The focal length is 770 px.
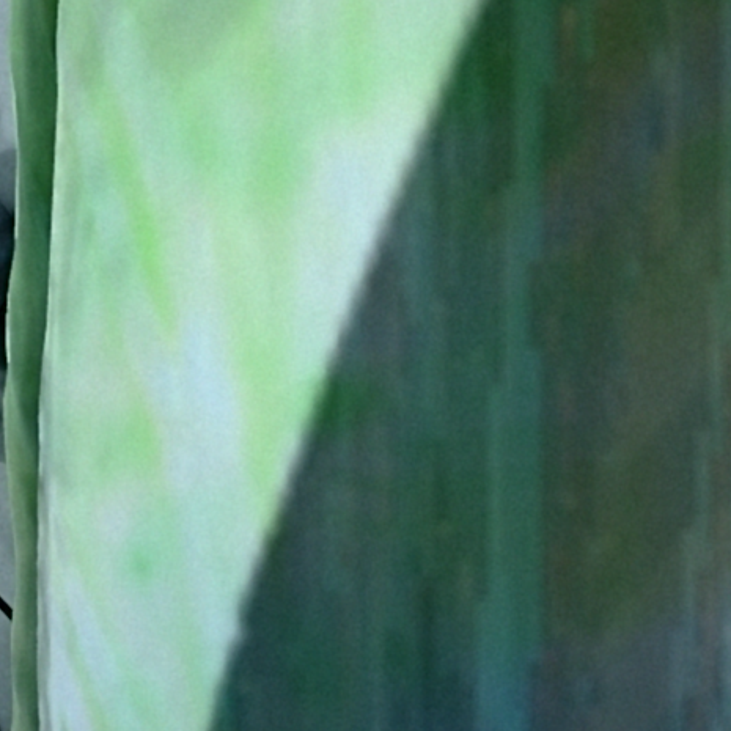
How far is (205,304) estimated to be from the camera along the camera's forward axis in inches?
1.80

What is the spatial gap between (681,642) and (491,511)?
13 mm

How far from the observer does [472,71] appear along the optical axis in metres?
0.040

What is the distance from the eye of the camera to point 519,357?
3.9 centimetres

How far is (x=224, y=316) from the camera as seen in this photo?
0.045 m

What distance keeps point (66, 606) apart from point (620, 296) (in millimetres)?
44

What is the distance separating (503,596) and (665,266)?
0.061 ft

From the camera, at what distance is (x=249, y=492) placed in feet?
0.144

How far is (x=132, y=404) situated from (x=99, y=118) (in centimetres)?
2.0

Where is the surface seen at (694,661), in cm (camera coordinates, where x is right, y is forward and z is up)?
(1.8, 4.0, -1.6)

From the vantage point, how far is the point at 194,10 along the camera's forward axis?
0.157 ft

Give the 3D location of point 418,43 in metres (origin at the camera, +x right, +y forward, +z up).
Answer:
(0.003, 0.041, 0.016)

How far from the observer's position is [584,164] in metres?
0.039

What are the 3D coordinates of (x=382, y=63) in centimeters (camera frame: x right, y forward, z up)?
(0.1, 4.1, 1.5)

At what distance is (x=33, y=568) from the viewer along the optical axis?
72 millimetres

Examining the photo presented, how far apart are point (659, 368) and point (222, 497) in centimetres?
2.5

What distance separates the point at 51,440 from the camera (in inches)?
2.40
